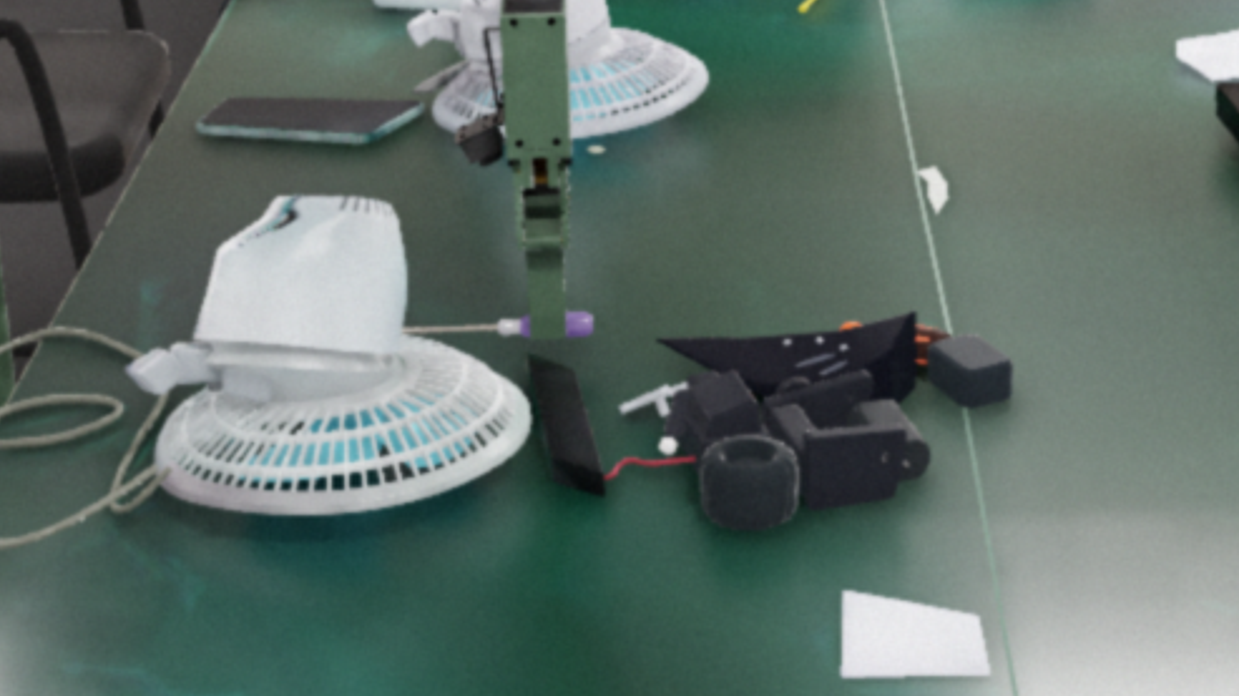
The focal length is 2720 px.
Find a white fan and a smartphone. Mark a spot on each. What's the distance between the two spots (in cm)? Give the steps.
White fan: at (297, 277), depth ≈ 156.7 cm
Smartphone: at (315, 121), depth ≈ 220.1 cm
Gap across the image ≈ 12.4 cm
Depth gap = 220.1 - 156.7 = 63.4 cm
Straight-line distance = √(gap across the image² + depth gap²) = √(12.4² + 63.4²) = 64.6 cm
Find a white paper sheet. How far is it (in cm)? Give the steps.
Location: (870, 631)
Edges: (842, 633), (982, 633)
Apparent size = 982 - 842 = 140 px
Real size ≈ 7.5 cm
Depth = focal length × real size / apparent size = 2720 × 7.5 / 140 = 145.7 cm
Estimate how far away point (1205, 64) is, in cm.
228.9
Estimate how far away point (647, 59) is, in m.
2.180
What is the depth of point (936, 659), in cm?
143.2
